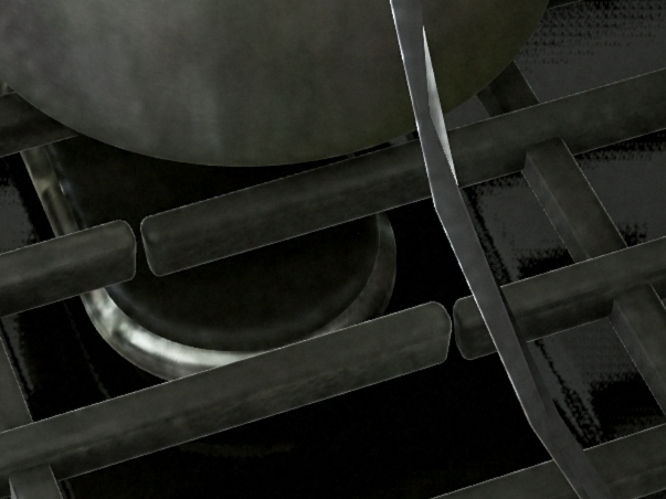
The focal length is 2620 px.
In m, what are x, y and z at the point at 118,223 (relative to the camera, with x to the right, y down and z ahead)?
(-0.051, -0.006, 0.623)

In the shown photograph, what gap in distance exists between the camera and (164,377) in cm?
65.9

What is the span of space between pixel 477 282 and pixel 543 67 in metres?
0.395

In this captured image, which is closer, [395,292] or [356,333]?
[356,333]

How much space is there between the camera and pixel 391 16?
593 millimetres

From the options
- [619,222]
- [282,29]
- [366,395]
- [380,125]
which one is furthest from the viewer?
[619,222]

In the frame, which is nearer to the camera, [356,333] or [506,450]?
[356,333]

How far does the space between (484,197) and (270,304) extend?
91mm

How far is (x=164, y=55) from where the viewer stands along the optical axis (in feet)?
1.956

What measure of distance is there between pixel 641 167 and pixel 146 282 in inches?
5.96

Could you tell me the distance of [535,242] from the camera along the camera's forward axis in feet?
2.329

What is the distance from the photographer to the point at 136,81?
607 mm

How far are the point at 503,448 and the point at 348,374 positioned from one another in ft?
0.240

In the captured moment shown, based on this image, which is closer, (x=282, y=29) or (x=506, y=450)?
(x=282, y=29)

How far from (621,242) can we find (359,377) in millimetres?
73

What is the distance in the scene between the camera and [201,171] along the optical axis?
2.249 ft

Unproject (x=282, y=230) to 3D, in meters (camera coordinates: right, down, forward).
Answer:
(-0.012, -0.005, 0.636)

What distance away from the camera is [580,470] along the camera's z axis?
0.377 metres

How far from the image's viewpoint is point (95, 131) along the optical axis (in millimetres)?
633

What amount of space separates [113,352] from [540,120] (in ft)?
0.419

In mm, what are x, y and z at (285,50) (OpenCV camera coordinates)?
(-11, -45, 593)

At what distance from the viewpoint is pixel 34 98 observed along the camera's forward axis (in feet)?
2.096

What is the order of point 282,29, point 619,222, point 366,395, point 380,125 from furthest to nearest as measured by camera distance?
point 619,222
point 366,395
point 380,125
point 282,29
